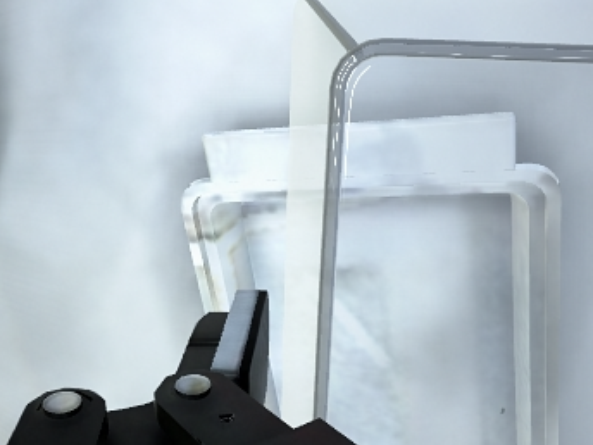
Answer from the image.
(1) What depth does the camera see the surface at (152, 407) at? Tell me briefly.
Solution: About 4.5 inches.
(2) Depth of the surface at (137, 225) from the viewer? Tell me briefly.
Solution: About 9.1 inches.
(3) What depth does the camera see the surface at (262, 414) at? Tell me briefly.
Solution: Around 4.1 inches.
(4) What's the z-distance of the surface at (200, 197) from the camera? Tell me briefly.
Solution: About 8.0 inches.
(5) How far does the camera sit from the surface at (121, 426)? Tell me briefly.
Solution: Approximately 4.3 inches.
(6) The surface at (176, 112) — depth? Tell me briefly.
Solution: About 8.3 inches.
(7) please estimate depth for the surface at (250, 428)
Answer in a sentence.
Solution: Its depth is about 3.9 inches.
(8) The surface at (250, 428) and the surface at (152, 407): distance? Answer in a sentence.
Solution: I'd say 0.8 inches.
